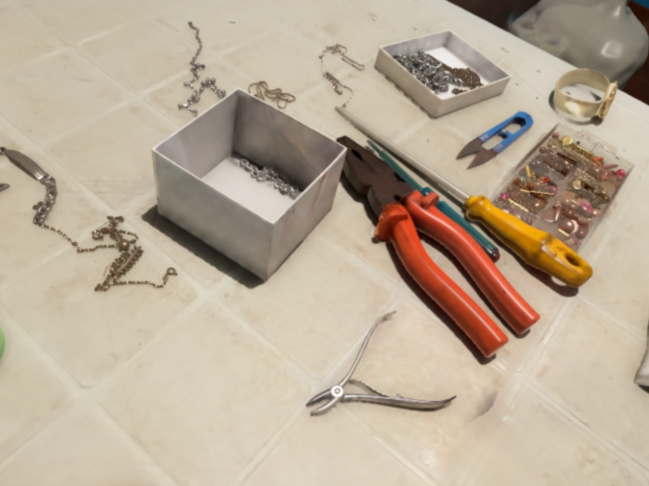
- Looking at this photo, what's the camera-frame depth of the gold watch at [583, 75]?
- Approx. 57.6cm.
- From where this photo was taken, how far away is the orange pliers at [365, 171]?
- Approx. 42.2cm.
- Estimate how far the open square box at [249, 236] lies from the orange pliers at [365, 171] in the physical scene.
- Approx. 12.3cm.
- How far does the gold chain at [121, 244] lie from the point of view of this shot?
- Approx. 35.7cm.
